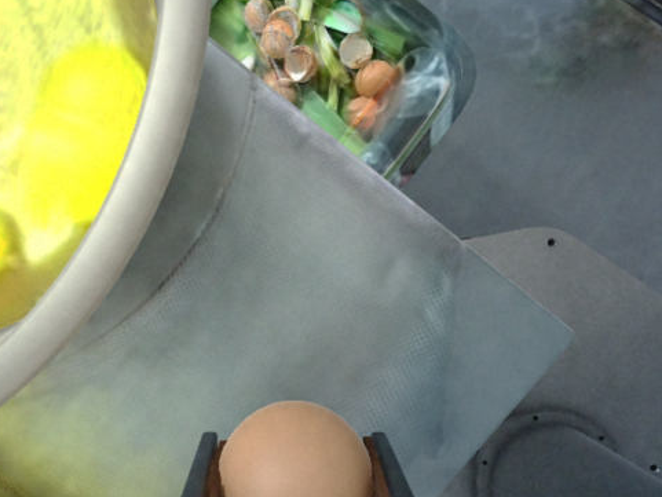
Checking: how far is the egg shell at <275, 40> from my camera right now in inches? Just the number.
21.0
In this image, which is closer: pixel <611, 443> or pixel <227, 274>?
pixel <227, 274>
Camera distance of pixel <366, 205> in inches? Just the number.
7.2
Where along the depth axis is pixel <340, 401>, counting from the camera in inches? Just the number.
7.1
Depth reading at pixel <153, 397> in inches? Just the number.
6.8
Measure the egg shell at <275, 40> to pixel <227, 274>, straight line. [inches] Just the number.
17.2
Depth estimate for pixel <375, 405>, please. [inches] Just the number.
7.1
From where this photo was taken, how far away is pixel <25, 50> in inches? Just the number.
6.1
